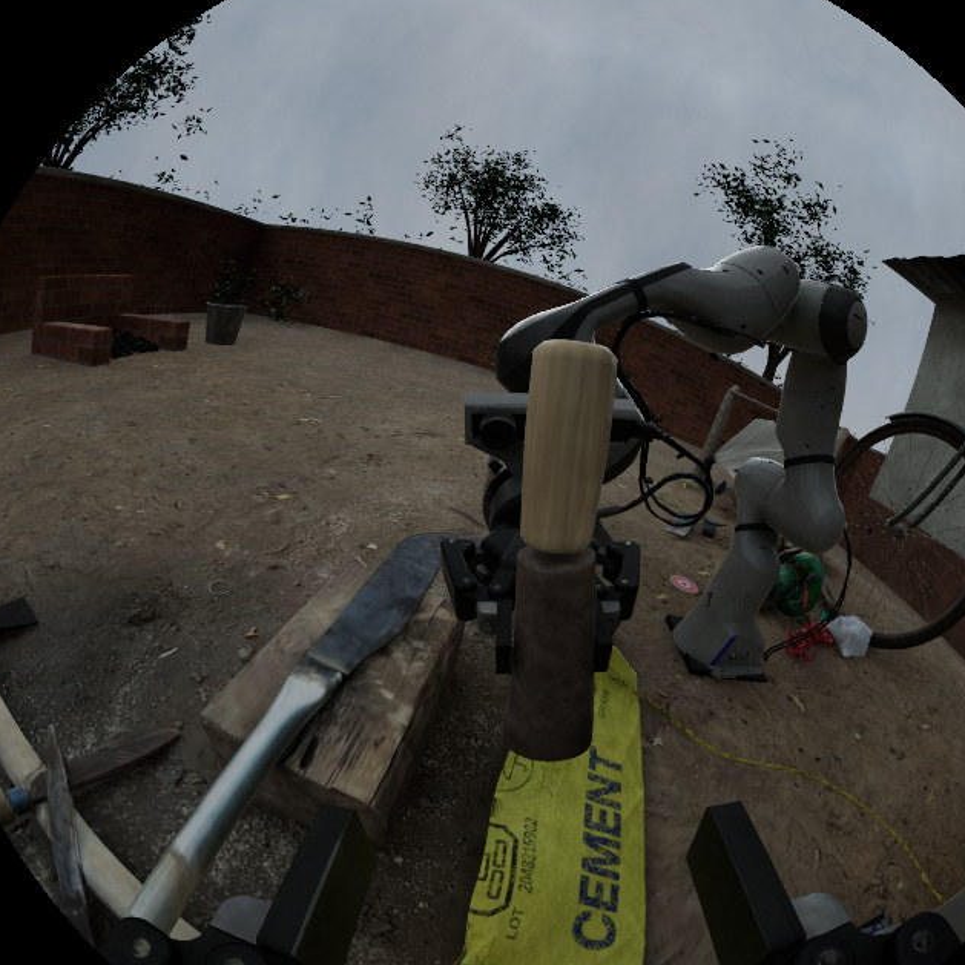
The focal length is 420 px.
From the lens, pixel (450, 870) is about 29.0 cm away.
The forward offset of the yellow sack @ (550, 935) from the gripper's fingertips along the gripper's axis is 8.6 cm.
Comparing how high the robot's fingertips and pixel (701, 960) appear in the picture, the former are higher.
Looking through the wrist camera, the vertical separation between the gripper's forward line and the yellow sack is 30.3 cm down.
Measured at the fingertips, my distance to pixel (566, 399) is 14.2 cm.
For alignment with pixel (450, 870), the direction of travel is left.
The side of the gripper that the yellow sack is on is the right.
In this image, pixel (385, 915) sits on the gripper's left.
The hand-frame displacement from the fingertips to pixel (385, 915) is 12.0 cm left, 29.1 cm down and 8.9 cm forward.
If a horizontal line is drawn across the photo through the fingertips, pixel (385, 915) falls below it.
